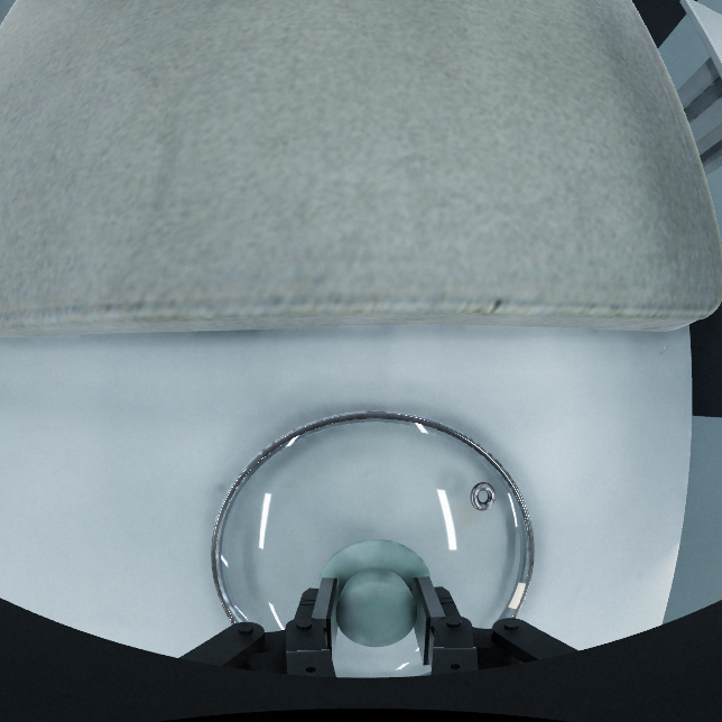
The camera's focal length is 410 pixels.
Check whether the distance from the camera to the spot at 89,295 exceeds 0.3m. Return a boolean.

false

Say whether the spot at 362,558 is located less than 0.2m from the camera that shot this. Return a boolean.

true

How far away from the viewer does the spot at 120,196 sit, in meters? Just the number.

0.158

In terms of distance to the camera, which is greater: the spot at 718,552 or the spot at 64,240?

spot at 718,552

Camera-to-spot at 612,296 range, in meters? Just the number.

0.154

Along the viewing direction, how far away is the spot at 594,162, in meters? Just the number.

0.157

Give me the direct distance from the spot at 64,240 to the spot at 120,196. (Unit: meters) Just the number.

0.036

